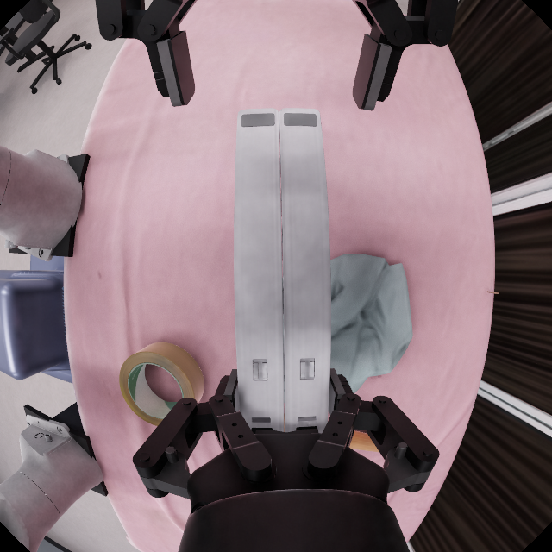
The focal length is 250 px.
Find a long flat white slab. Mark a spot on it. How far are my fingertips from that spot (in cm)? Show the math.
Where the fingertips would meet: pixel (283, 381), depth: about 17.7 cm
Long flat white slab: pixel (253, 226), depth: about 15.8 cm
Forward = object depth - fingertip depth = 15.8 - 17.7 = -1.9 cm
Right of the fingertips: about -2.0 cm
Down from the fingertips: about -10.9 cm
Distance = sqrt(forward^2 + right^2 + down^2) = sqrt((-1.9)^2 + (-2.0)^2 + (-10.9)^2) = 11.2 cm
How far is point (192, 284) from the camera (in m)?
0.316
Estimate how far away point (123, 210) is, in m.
0.312
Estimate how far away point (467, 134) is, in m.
0.318
